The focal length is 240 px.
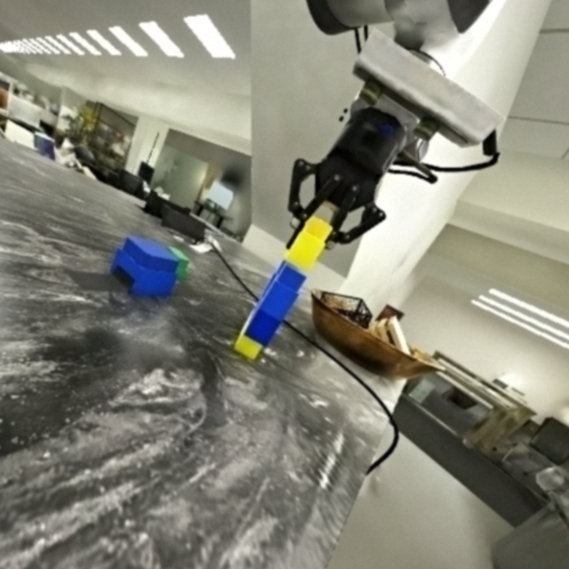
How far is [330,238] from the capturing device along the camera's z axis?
1.117ft

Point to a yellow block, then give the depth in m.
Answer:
(313, 238), 0.301 m

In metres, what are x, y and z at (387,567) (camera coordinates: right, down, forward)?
(0.508, 1.474, 1.192)

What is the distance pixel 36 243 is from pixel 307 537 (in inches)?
16.74

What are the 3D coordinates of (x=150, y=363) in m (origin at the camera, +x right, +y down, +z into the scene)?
(-0.129, 0.077, 0.205)

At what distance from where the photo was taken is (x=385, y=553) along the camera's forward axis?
1262 mm

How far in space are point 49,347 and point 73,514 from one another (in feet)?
0.41

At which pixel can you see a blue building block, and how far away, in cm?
[292,280], 27.9 cm

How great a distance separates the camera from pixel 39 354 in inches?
5.78

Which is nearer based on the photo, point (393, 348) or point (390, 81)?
point (390, 81)

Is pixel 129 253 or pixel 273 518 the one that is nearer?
pixel 273 518

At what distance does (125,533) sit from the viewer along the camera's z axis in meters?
0.09

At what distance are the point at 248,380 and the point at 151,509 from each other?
16.5cm

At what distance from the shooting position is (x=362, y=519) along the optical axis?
4.504 feet

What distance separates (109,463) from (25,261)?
0.25 meters

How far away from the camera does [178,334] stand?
0.28 meters

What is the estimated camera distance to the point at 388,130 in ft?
1.00

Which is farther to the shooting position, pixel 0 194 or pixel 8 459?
pixel 0 194

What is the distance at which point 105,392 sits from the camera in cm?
15.2

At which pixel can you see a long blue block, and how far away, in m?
(258, 333), 0.286 m
